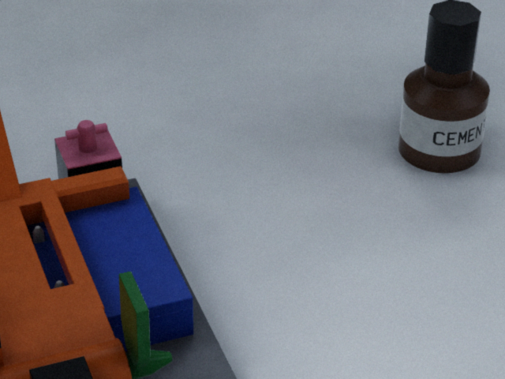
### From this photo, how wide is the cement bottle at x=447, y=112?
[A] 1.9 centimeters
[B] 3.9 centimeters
[B]

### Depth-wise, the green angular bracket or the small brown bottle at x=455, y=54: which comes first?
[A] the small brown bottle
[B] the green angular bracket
[B]

